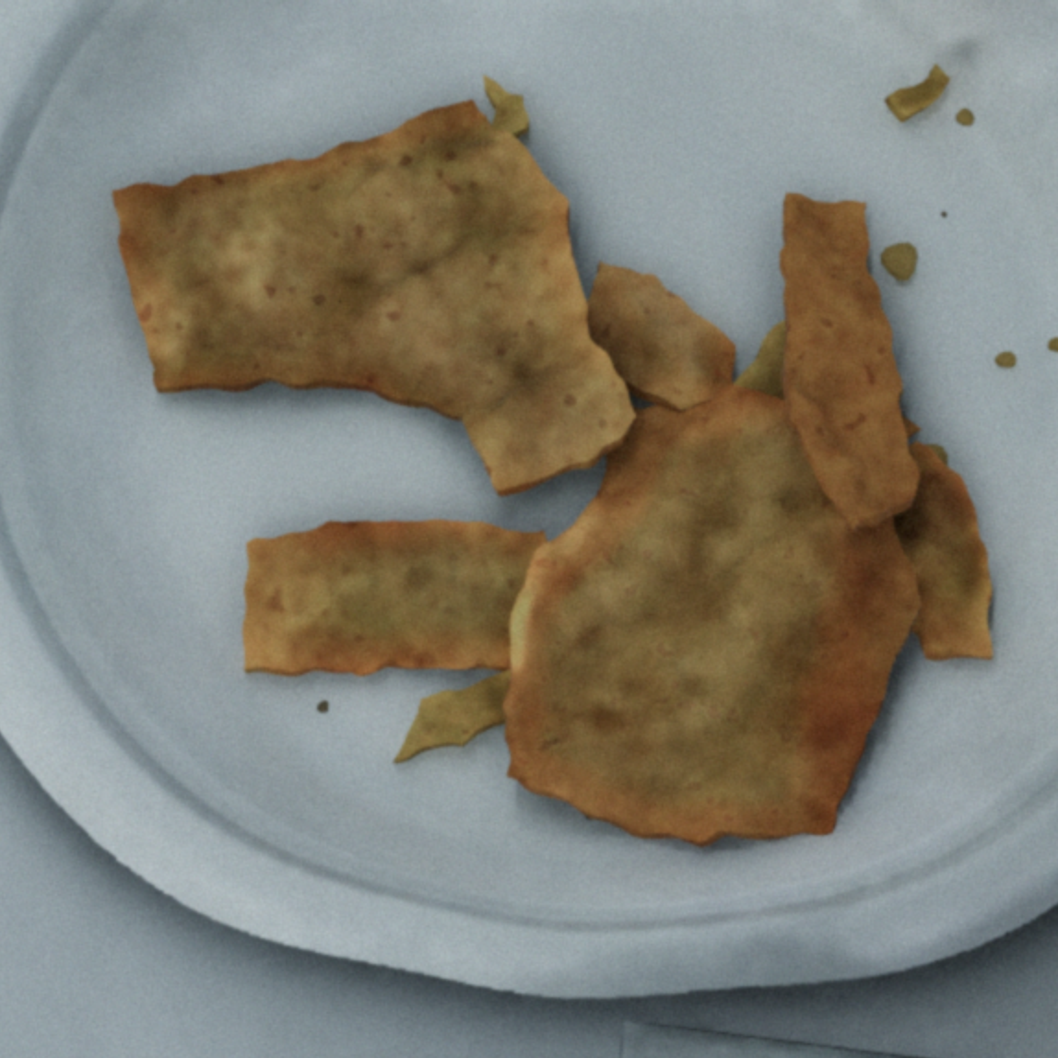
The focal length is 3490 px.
Q1. Grasp planning: width of the crisp at column 852, row 415?
A1. 0.012 meters

Q2. How far off is the crisp at column 852, row 415 from whoever took this picture?
A2. 0.360 meters

